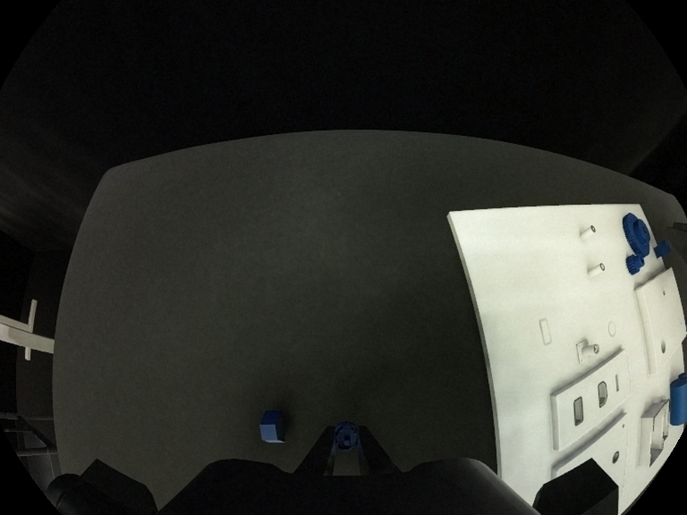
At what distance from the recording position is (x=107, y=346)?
0.154 metres

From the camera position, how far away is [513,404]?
0.449 feet

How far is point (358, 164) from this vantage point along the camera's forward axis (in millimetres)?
221

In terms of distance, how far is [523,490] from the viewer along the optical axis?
0.107m

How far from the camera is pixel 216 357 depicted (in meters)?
0.158

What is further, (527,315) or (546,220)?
(546,220)

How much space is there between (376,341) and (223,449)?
13.1cm

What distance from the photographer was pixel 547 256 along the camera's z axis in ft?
0.592

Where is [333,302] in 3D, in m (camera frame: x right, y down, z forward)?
(-0.007, 0.030, 0.174)

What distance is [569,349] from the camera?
0.488 ft

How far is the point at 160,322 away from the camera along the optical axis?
166 mm

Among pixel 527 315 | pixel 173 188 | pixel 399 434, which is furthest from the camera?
pixel 173 188

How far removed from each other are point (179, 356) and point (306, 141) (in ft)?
0.706

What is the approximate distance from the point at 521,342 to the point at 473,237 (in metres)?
0.089

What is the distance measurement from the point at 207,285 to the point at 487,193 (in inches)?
9.79

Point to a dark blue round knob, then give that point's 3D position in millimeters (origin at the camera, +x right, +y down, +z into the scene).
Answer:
[345, 434], at (1, 94, 117)

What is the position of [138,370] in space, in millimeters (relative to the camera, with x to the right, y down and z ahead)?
(-162, 89, 149)

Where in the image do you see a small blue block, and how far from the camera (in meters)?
(271, 419), 0.125 meters

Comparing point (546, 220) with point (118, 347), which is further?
point (546, 220)
